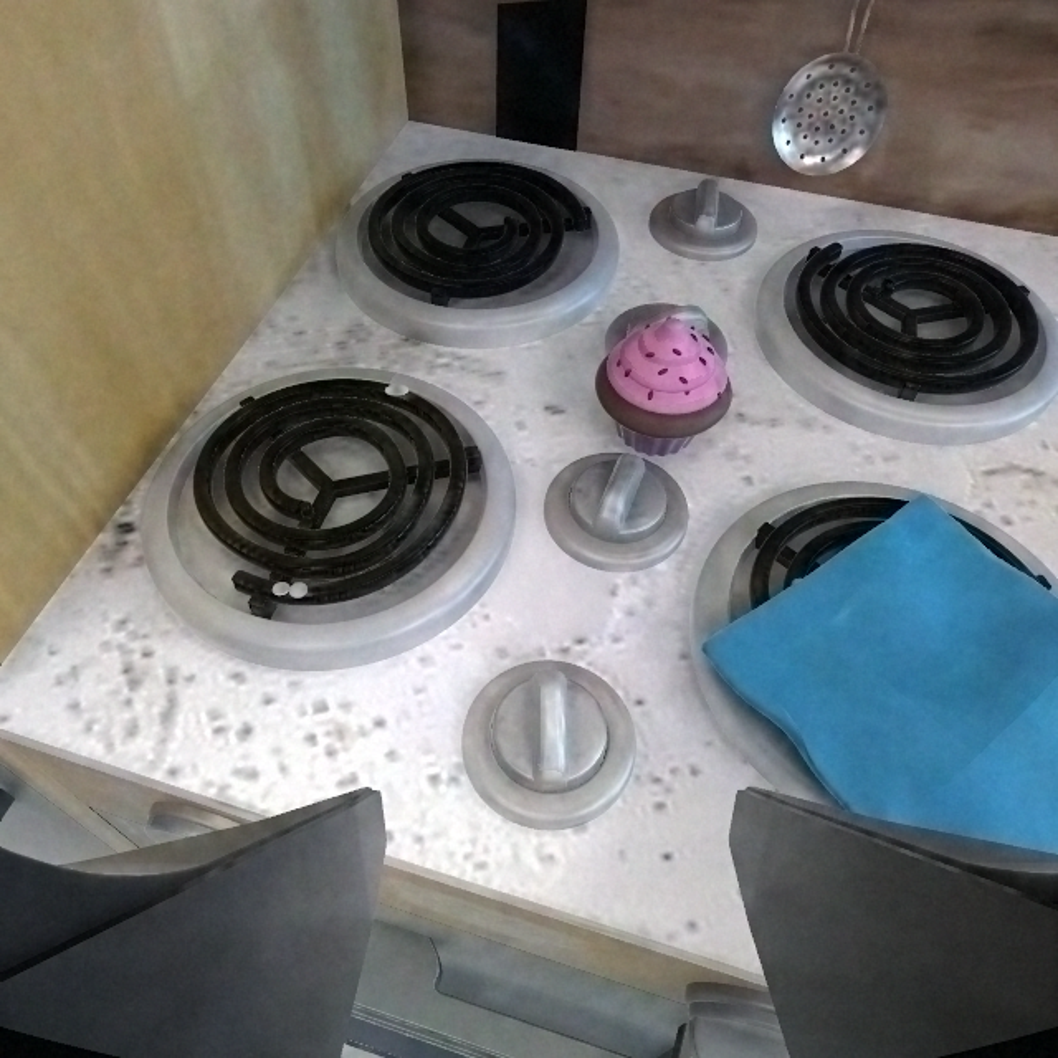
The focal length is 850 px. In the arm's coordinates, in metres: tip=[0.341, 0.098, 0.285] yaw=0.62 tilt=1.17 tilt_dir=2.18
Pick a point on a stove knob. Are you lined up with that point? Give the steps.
Stove knob: pixel (569, 733)
Where the gripper would land, going straight down: (526, 1021)
Offset right in the picture ≈ 0.011 m
Offset up in the picture ≈ 0.061 m
Picture right, in the arm's axes = (cos(yaw), sin(yaw)) = (cos(0.62), sin(0.62)) = (0.814, 0.581)
Picture up, in the arm's axes = (-sin(yaw), cos(yaw)) = (-0.581, 0.814)
Move = offset right × picture right + offset up × picture up = 0.011 × (0.814, 0.581) + 0.061 × (-0.581, 0.814) = (-0.026, 0.056) m
New position = tip + move = (0.341, 0.098) + (-0.026, 0.056) = (0.315, 0.154) m
Distance to move = √((-0.026)² + 0.056²) = 0.062 m
Lined up (within 0.02 m)? 0.062 ≥ 0.02, so no
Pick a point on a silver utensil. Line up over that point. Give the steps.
Silver utensil: pixel (870, 76)
Where the gripper would land, going straight down: (526, 1021)
Offset right in the picture ≈ 0.156 m
Offset up in the picture ≈ 0.364 m
Picture right, in the arm's axes = (cos(yaw), sin(yaw)) = (cos(0.62), sin(0.62)) = (0.814, 0.581)
Picture up, in the arm's axes = (-sin(yaw), cos(yaw)) = (-0.581, 0.814)
Move = offset right × picture right + offset up × picture up = 0.156 × (0.814, 0.581) + 0.364 × (-0.581, 0.814) = (-0.084, 0.387) m
New position = tip + move = (0.341, 0.098) + (-0.084, 0.387) = (0.257, 0.485) m
Distance to move = √((-0.084)² + 0.387²) = 0.396 m
Lined up before moving (within 0.02 m)? 0.396 ≥ 0.02, so no
